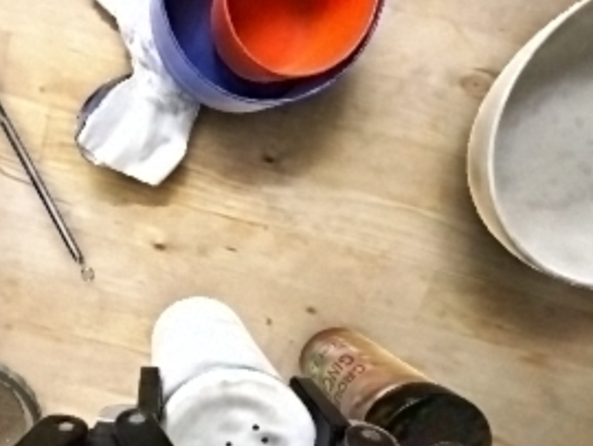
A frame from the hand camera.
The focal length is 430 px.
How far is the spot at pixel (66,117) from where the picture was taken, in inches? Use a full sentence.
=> The distance from the camera to the spot at pixel (66,117) is 9.1 in.
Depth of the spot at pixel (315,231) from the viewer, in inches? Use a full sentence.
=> Looking through the camera, the spot at pixel (315,231) is about 11.4 in away.
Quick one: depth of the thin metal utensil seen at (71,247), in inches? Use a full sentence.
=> The camera sees the thin metal utensil seen at (71,247) at a depth of 9.0 in.
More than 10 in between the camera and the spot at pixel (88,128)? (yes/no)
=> no
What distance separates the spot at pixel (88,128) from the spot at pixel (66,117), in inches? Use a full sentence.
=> Going straight from the spot at pixel (88,128) to the spot at pixel (66,117) covers 1.4 in.
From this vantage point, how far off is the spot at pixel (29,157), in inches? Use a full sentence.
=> The distance between the lens and the spot at pixel (29,157) is 8.8 in.
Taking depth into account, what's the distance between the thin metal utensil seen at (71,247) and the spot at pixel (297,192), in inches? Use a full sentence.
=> The thin metal utensil seen at (71,247) and the spot at pixel (297,192) sit about 5.6 in from each other.
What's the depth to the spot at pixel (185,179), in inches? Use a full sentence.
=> Measured from the camera, the spot at pixel (185,179) is 10.2 in away.
